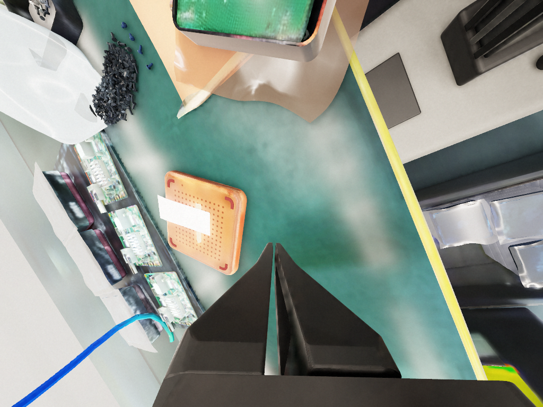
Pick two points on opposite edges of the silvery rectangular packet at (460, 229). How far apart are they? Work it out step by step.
True size: about 15.1 cm
Edge pixels: (455, 204), (464, 244)
Size in pixels = sqrt((464 - 455)^2 + (244 - 204)^2) = 41 px
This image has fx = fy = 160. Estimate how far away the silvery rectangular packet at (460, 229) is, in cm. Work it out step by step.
Depth = focal length * true size / size in pixels = 160 * 15.1 / 41 = 58.9 cm
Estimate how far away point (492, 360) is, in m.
0.458
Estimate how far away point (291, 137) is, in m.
0.157
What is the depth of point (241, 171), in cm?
18.8
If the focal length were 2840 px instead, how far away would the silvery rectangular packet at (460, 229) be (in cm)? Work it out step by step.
Depth = focal length * true size / size in pixels = 2840 * 15.1 / 41 = 1046.0 cm
